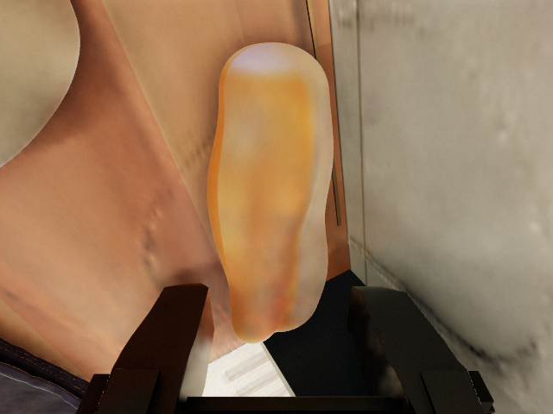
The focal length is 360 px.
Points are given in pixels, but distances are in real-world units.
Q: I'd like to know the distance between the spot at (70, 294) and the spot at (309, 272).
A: 7.5 centimeters
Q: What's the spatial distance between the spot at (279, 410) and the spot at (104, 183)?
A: 7.5 centimeters
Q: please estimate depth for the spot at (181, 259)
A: 12.3 centimeters
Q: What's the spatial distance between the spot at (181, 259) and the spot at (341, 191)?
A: 6.4 centimeters
